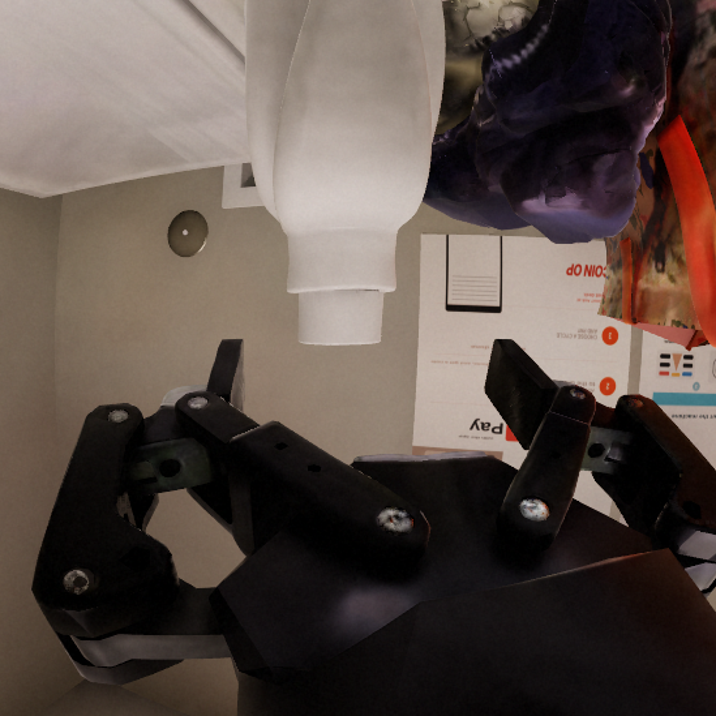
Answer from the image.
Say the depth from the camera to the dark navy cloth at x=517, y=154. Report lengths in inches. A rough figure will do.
15 in
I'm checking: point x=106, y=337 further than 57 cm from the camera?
yep
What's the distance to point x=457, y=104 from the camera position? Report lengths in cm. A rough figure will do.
41 cm
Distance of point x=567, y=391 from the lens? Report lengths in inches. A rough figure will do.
5 in
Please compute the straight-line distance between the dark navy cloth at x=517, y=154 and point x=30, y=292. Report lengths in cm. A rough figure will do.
114 cm
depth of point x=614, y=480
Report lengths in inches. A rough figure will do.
5 in
